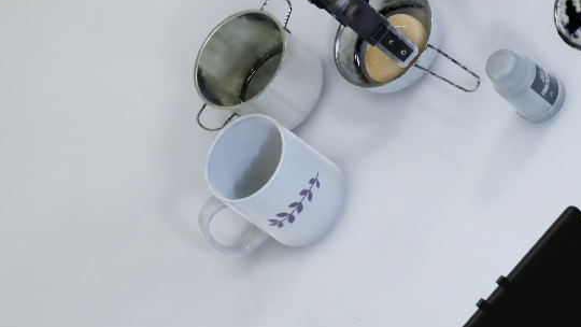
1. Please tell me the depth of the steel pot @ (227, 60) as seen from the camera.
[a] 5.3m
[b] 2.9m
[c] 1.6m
[b]
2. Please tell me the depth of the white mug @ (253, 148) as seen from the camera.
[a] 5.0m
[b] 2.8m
[b]
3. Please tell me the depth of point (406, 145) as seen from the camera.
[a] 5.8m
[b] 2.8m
[b]
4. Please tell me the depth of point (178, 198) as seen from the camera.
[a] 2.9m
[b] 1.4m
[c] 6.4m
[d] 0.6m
[a]
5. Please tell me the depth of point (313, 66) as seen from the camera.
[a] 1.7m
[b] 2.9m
[b]
